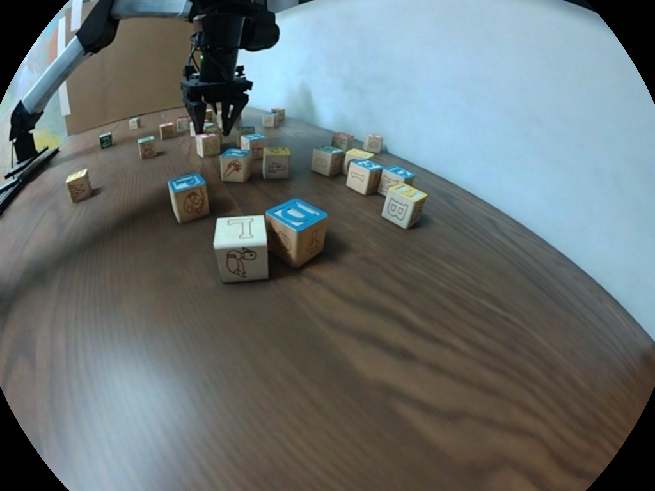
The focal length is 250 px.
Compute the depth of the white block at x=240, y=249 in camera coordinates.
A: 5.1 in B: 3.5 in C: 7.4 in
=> A
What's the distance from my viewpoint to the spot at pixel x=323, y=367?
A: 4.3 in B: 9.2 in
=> A
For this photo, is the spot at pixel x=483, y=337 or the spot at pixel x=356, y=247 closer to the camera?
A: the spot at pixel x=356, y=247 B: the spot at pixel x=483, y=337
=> B
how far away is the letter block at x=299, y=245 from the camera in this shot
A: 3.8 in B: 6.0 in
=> B
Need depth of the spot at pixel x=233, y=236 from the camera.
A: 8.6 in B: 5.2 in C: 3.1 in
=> B
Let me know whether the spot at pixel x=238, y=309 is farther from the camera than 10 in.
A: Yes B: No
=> B
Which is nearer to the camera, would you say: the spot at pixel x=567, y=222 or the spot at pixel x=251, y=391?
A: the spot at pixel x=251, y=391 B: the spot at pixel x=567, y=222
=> A
